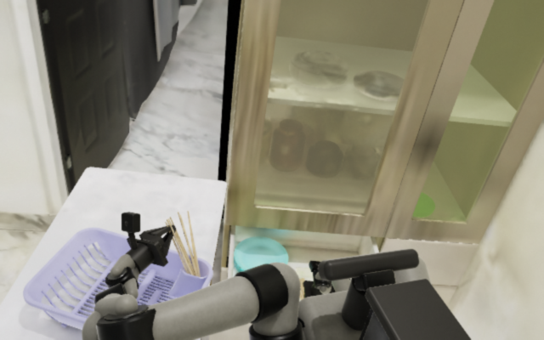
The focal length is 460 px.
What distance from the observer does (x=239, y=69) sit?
1374 millimetres

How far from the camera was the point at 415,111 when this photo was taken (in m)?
1.46

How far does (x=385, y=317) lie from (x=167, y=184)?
43.40 inches

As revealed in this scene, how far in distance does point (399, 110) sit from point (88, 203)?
1.03 m

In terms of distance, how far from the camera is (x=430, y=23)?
4.282ft

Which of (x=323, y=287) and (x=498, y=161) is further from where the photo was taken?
(x=498, y=161)

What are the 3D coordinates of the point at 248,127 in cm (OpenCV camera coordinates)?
(-7.5, -13.5, 148.6)

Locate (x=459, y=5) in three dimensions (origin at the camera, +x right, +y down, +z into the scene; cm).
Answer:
(51.9, -45.5, 127.8)

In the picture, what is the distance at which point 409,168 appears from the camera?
1.58 metres

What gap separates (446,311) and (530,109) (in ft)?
3.45

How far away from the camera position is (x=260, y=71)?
4.527ft

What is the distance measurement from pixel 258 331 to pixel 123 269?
35.8 cm

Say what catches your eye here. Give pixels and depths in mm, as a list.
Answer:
- purple dish rack [120, 244]: 1269 mm

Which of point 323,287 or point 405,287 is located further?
point 323,287

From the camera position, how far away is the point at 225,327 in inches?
28.44

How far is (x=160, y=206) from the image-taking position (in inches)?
59.45

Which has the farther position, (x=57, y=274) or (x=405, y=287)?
(x=57, y=274)

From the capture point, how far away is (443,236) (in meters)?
1.77
